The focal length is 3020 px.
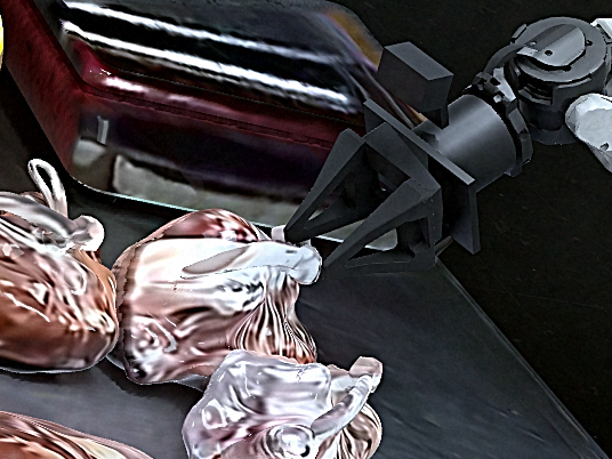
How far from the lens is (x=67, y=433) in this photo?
1511 mm

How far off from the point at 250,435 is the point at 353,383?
81 millimetres

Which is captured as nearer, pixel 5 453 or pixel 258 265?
pixel 5 453

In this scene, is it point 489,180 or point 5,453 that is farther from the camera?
point 489,180

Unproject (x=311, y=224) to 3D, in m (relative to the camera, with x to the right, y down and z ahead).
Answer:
(0.003, -0.003, 1.926)

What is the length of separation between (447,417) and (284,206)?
21.0cm

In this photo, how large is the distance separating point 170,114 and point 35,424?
0.632 meters

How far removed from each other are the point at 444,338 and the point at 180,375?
0.322 meters

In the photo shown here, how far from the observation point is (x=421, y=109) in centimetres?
186.4

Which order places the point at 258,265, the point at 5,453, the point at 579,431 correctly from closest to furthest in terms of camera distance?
the point at 5,453 < the point at 258,265 < the point at 579,431

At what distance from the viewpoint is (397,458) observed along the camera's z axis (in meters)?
1.942

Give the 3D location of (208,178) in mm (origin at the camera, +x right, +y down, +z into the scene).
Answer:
(-68, -35, 2104)

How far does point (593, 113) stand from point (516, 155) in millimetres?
56

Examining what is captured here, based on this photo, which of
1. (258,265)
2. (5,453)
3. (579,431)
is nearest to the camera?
(5,453)

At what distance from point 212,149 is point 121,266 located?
0.212m

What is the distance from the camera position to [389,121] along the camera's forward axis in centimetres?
193.2

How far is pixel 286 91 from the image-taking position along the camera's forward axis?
2197 mm

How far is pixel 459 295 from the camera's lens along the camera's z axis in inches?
87.64

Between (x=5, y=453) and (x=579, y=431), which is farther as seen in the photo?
(x=579, y=431)

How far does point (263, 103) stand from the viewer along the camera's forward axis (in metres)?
2.143

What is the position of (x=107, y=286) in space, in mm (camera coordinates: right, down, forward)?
(-123, 35, 1877)

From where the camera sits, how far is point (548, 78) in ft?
6.394

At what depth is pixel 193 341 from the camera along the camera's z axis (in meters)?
1.878
